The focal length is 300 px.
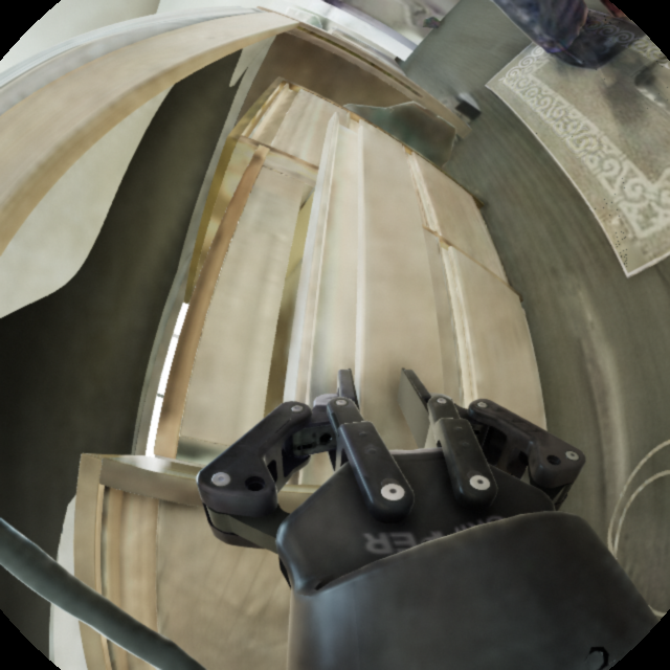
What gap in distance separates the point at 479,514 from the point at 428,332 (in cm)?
16.0

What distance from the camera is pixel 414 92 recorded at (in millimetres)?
860

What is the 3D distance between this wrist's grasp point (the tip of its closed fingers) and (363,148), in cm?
26.3

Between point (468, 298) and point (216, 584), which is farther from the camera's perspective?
point (468, 298)

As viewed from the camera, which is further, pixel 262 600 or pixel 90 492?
pixel 262 600

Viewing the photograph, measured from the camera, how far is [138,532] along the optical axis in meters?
0.15

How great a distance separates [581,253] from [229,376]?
77.1 cm

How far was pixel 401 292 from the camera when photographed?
214 millimetres

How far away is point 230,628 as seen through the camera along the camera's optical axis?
0.14 m

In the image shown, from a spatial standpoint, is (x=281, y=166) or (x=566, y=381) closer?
(x=281, y=166)

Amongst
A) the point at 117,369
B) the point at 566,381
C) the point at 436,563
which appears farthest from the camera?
the point at 117,369

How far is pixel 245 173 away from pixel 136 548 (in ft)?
1.27

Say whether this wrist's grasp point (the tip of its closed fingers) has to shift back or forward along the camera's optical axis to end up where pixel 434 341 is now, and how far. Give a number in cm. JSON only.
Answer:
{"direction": "forward", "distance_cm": 4.3}

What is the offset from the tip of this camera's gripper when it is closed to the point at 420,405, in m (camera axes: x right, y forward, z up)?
(0.016, -0.039, -0.004)

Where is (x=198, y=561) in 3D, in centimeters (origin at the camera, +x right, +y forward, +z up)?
(-9.9, 15.6, -16.4)

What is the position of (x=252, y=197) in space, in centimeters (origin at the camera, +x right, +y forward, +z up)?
(-10.0, 32.7, 16.7)

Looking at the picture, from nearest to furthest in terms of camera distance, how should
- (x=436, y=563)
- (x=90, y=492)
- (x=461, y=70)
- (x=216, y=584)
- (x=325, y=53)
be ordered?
(x=436, y=563) → (x=90, y=492) → (x=216, y=584) → (x=325, y=53) → (x=461, y=70)

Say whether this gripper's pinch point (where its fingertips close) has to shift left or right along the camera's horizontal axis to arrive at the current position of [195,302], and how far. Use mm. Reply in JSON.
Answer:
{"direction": "left", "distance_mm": 138}

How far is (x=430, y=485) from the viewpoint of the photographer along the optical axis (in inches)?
3.06

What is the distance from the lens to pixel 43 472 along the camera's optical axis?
0.724 ft

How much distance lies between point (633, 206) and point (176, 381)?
877 mm

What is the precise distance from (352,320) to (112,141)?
0.33 metres

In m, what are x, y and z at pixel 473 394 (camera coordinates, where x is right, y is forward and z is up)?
(0.194, 0.382, -0.083)

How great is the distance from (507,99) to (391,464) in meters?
1.37

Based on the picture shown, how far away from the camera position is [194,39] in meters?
0.23

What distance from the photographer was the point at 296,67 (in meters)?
0.80

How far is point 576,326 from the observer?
0.52 meters
